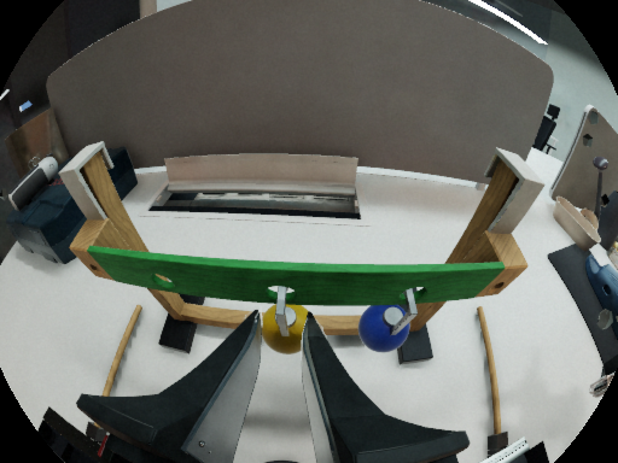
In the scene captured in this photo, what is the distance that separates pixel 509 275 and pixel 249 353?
13.3 cm

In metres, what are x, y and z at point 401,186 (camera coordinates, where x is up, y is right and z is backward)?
(0.087, 0.178, -0.418)

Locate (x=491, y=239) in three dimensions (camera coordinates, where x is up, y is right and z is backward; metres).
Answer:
(-0.004, 0.098, -0.097)

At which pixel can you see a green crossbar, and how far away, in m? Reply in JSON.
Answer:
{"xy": [353, 289], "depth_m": 0.096}

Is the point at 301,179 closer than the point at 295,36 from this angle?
No

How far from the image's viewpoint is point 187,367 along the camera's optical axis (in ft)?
0.587

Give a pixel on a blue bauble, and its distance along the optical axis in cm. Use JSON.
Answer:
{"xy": [394, 324], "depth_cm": 11.8}

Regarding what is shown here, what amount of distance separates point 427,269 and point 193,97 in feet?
1.420

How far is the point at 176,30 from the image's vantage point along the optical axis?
0.237m

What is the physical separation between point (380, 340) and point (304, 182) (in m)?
0.327

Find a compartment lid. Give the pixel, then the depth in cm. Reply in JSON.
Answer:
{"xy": [209, 168], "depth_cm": 39.5}

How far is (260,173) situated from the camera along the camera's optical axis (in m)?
0.399

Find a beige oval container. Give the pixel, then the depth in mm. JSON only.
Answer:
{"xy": [570, 224], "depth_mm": 320}

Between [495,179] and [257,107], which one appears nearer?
[495,179]

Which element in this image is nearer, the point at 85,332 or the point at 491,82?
the point at 85,332

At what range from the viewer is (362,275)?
8.7 centimetres

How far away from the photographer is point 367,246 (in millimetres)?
303

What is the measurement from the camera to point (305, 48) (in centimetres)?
27.7

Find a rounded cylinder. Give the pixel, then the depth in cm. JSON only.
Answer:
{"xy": [54, 164], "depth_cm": 26.9}

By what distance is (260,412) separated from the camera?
156 mm

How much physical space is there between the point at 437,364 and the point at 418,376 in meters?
0.026

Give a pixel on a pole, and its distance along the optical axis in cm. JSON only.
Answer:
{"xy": [481, 316], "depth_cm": 20.9}

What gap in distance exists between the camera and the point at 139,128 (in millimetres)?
361
